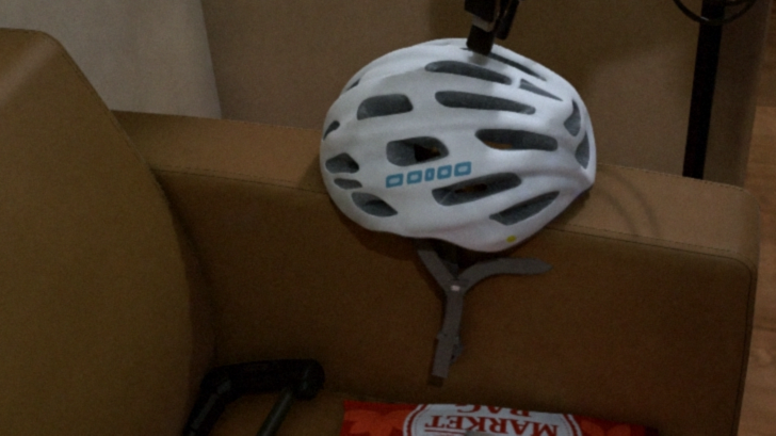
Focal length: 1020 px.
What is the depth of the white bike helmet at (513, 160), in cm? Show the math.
Real size ≈ 19.9 cm
Endpoints: (387, 232), (589, 117)
Apparent size = sqrt((589 - 387)^2 + (232 - 117)^2) = 232 px
Distance from the camera = focal length * real size / apparent size = 1020 * 19.9 / 232 = 87.5 cm
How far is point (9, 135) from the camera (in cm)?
88.9
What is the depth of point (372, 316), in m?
1.023
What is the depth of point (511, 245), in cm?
86.5
